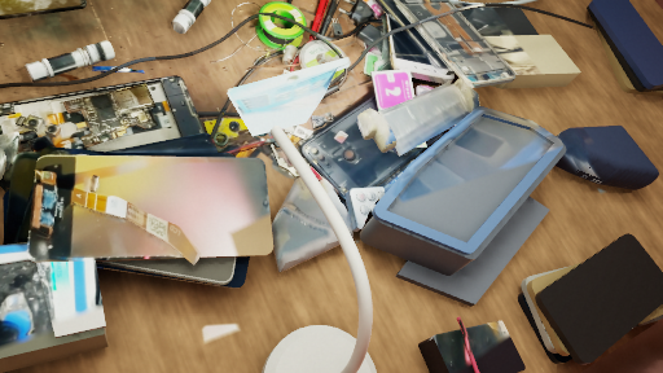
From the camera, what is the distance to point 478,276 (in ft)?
1.636

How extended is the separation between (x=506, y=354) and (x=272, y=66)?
336 mm

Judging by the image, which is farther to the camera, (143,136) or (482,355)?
(143,136)

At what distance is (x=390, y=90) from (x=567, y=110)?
0.239 meters

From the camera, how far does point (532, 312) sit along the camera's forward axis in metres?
0.495

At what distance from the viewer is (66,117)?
0.456m

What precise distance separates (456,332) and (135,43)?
38.8cm

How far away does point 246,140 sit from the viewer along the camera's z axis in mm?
504

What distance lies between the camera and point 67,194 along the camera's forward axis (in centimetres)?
38.4

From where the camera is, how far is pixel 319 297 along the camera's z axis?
1.493ft

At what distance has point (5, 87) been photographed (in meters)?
0.457

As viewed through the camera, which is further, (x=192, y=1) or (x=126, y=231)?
(x=192, y=1)

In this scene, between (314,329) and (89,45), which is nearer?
(314,329)

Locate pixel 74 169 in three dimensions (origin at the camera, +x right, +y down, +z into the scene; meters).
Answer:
(-0.183, -0.012, 0.392)

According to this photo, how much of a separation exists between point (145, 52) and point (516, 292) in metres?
0.412

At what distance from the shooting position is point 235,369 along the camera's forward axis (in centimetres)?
41.0

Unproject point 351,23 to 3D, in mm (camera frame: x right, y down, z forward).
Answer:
(22, -179, 607)
